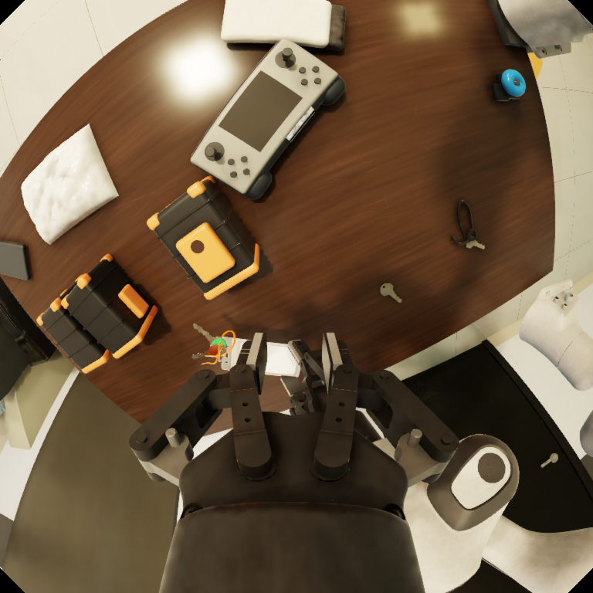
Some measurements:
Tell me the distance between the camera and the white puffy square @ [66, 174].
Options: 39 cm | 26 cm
26 cm
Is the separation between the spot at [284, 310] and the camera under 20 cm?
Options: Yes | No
No
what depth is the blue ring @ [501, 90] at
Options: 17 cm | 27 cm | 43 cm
27 cm
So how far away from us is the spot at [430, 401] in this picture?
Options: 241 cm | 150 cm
150 cm
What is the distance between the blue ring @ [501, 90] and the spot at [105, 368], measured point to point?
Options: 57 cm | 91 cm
91 cm
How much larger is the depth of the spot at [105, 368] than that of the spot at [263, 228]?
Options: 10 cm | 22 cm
10 cm
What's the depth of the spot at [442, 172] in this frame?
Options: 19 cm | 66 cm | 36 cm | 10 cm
36 cm
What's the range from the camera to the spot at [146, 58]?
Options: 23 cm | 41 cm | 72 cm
23 cm
